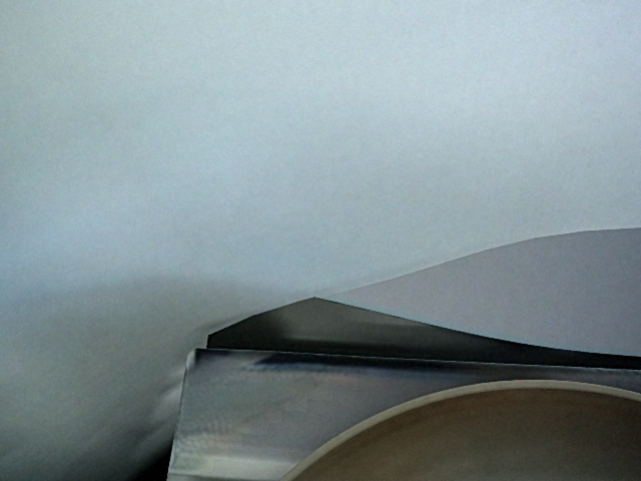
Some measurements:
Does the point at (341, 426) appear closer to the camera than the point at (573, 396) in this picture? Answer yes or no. no
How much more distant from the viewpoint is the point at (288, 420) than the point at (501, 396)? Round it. approximately 3 cm
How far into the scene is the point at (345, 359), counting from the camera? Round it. approximately 22 cm
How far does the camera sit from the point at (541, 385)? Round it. approximately 18 cm
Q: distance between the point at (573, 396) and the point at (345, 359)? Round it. approximately 7 cm
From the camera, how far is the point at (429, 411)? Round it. approximately 19 cm
